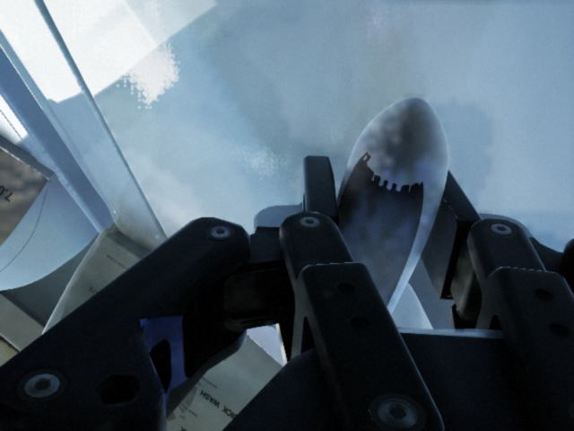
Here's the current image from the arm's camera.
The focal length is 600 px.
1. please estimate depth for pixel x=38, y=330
I'd estimate 34.8 inches.
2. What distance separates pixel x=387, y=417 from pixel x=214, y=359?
2.2 inches
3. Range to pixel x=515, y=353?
Roughly 3.6 inches from the viewpoint.
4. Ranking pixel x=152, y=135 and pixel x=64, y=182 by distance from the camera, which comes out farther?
Pixel x=64, y=182 is more distant.
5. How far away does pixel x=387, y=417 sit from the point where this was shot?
Depth: 2.9 inches.
